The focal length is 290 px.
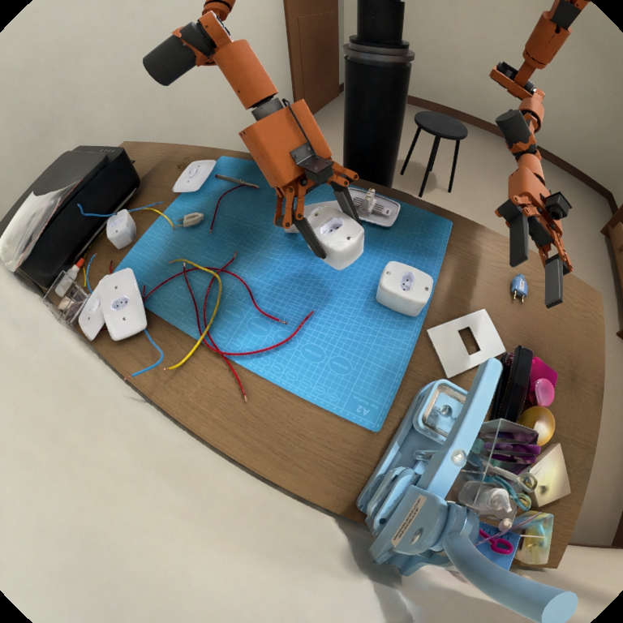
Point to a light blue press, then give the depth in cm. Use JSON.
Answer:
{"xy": [433, 532], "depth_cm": 14.1}

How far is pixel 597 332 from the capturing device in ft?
1.315

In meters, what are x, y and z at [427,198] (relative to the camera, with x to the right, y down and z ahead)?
(0.719, -0.704, 1.600)

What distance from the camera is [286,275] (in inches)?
19.28

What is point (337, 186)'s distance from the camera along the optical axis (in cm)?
35.9

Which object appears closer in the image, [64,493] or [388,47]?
[64,493]

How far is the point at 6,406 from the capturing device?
0.314 ft

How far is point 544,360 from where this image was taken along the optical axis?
392 mm

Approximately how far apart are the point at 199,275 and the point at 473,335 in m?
0.491

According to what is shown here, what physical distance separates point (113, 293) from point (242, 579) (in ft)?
1.642

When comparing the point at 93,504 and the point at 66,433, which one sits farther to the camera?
the point at 66,433

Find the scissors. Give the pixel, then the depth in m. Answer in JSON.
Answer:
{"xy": [513, 478], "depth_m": 0.231}

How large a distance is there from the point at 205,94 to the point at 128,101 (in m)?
0.478

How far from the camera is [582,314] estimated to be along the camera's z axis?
423 millimetres

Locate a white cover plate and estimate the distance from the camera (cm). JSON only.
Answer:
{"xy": [450, 364], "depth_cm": 40.0}

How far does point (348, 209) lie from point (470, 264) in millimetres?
280

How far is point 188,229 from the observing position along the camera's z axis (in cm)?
55.8

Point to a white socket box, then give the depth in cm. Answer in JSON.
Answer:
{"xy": [344, 237], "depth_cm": 36.9}

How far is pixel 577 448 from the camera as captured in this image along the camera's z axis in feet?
1.025

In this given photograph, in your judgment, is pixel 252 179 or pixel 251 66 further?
pixel 252 179

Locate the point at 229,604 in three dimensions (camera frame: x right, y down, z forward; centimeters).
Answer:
(-3.6, 13.1, 7.7)
